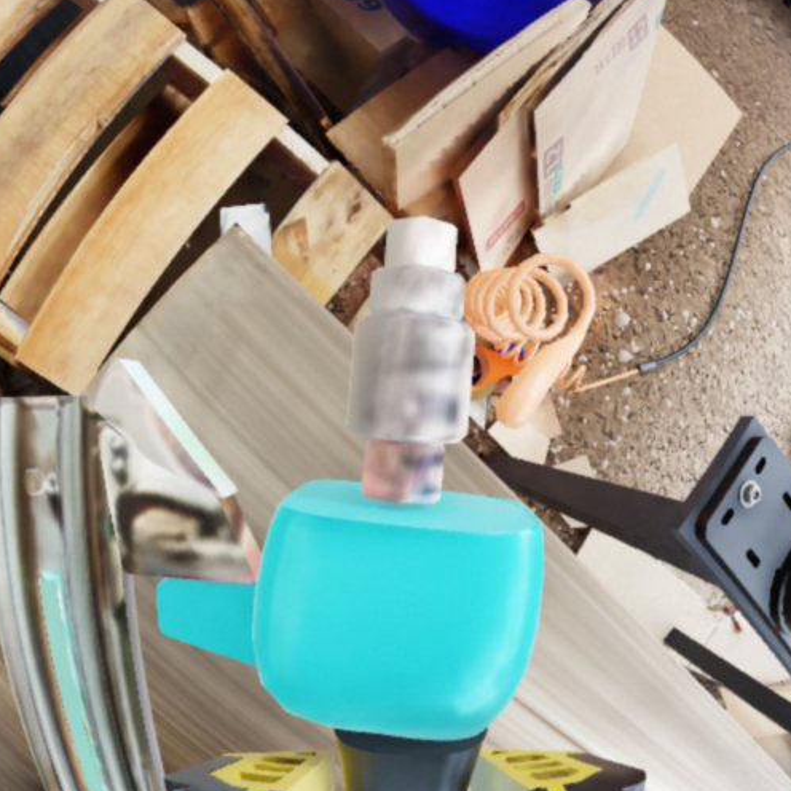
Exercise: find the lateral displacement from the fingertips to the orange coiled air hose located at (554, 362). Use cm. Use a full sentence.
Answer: The lateral shift required before the jaws line up with the orange coiled air hose located at (554, 362) is 6.4 centimeters right.
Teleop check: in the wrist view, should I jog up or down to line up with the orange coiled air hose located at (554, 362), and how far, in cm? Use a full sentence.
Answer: In the gripper's frame, the orange coiled air hose located at (554, 362)'s up/down displacement from the approach line is 14.0 centimeters up.
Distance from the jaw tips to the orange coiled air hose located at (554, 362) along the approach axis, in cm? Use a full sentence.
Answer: Measured along the approach axis, the fingertips are short of the orange coiled air hose located at (554, 362) by 5.5 centimeters.
